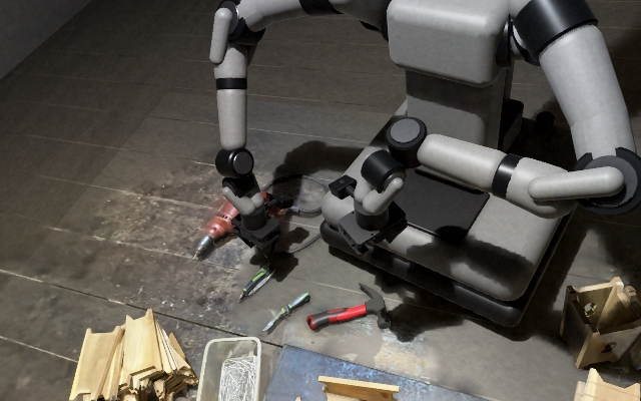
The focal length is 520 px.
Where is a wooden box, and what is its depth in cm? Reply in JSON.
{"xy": [609, 331], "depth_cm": 92.3}
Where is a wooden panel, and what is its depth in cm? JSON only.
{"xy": [135, 362], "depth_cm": 106.7}
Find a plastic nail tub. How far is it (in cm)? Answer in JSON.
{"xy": [222, 346], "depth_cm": 113.7}
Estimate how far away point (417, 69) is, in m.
0.910
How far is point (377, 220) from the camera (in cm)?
86.1
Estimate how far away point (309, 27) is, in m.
2.073
